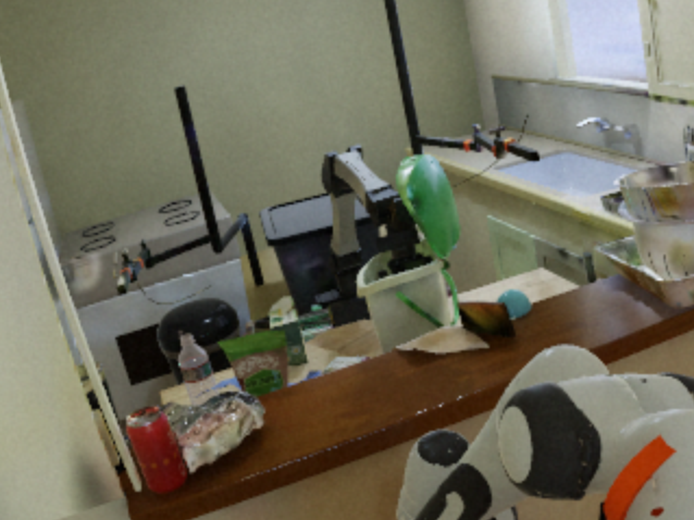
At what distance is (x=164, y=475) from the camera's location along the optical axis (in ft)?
4.040

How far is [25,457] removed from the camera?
120.4 centimetres

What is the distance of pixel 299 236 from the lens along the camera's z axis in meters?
2.503

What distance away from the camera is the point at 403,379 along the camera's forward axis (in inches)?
56.52

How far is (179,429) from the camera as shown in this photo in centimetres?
130.8

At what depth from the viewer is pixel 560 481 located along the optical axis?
2.192ft

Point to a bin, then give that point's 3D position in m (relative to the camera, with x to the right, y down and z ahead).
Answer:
[399,327], at (0.111, 0.144, 1.798)

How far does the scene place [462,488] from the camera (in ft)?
2.924

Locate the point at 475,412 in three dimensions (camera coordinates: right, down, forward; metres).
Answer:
(0.205, 0.245, 1.336)

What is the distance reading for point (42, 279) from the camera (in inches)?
45.59
